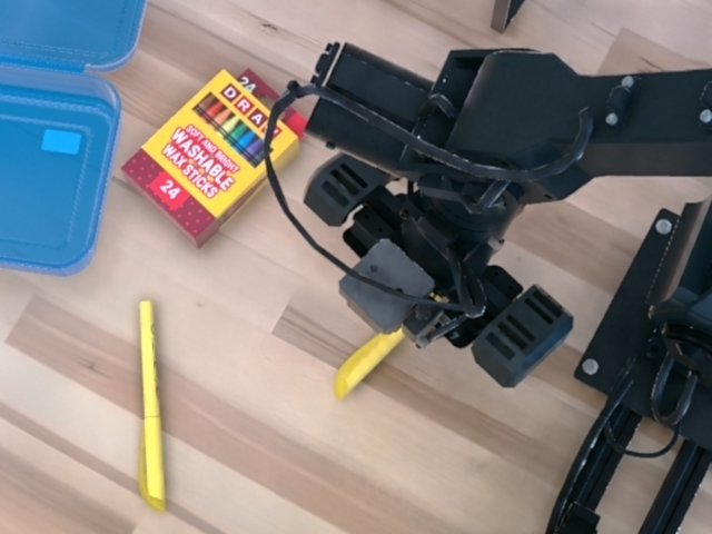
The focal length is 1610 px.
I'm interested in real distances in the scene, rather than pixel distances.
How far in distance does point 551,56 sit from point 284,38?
0.351 metres

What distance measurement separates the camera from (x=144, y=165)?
41.82 inches

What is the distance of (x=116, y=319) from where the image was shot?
3.496 ft

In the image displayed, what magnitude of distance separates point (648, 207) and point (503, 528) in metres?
0.238

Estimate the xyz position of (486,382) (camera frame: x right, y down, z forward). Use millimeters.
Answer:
(85, 75, 1053)

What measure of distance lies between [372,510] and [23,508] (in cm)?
22.4

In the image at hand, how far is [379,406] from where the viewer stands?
104.9 cm

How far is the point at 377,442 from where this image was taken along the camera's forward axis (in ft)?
3.423

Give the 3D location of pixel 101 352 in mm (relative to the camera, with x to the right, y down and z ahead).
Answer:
(-167, 56, 1060)

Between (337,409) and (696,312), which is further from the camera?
(337,409)

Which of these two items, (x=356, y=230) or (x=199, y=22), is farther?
(x=199, y=22)

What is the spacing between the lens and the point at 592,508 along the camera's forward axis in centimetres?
101.1

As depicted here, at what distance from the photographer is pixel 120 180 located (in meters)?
1.090

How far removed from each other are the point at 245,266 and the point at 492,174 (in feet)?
1.056

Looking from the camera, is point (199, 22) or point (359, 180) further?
point (199, 22)

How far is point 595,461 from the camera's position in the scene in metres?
1.019

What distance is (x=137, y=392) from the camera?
1053mm
